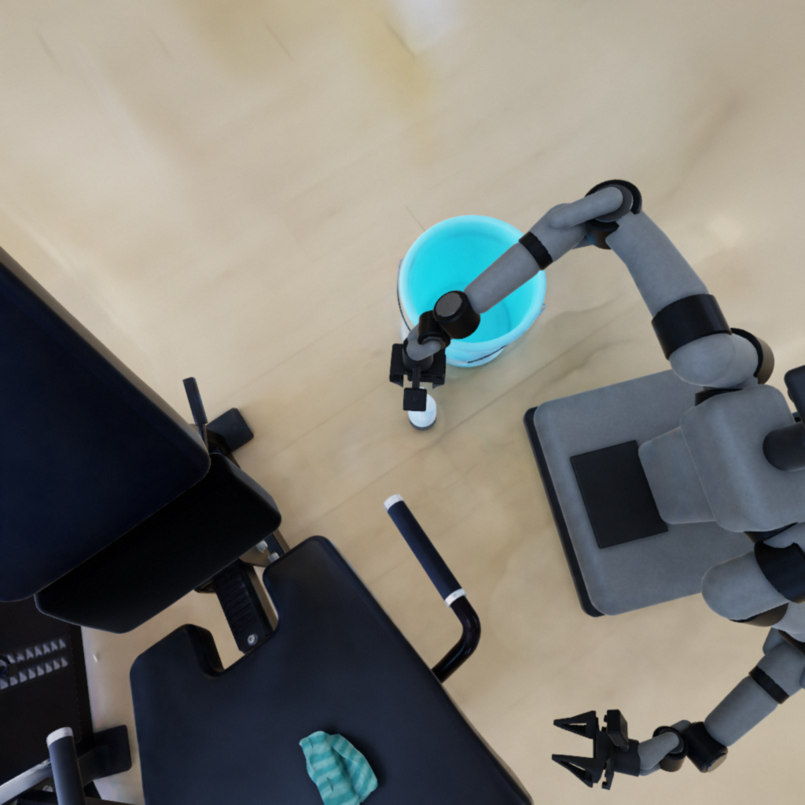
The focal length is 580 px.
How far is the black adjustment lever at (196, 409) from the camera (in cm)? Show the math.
Actual size ≈ 10.9 cm
Edges: (188, 378), (207, 444)
Size in the image = √((207 − 188)² + (444 − 378)²) = 69 px
Distance = focal length × actual size / size in the image = 580 × 10.9 / 69 = 91.6 cm
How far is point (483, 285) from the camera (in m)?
0.929
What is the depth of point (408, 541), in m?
0.873
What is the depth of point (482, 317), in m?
1.544
